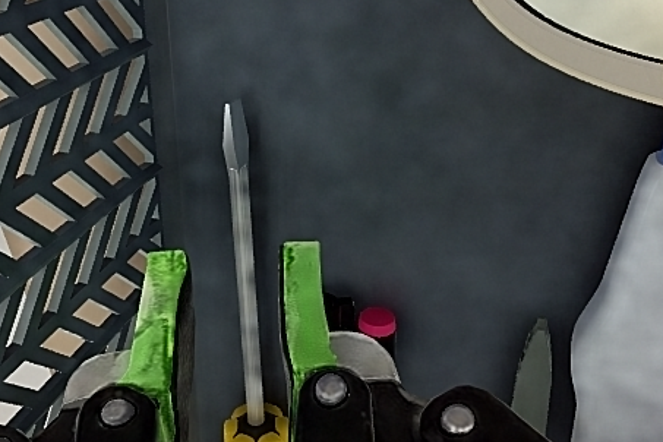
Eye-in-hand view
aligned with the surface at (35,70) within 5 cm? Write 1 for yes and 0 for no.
0

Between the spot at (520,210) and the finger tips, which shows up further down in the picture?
the finger tips

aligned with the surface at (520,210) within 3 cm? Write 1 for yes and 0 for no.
0

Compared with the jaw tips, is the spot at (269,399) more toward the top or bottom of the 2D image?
bottom

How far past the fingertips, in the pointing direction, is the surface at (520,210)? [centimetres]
roughly 1.5 cm

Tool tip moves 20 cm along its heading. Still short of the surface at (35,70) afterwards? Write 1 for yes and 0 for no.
0

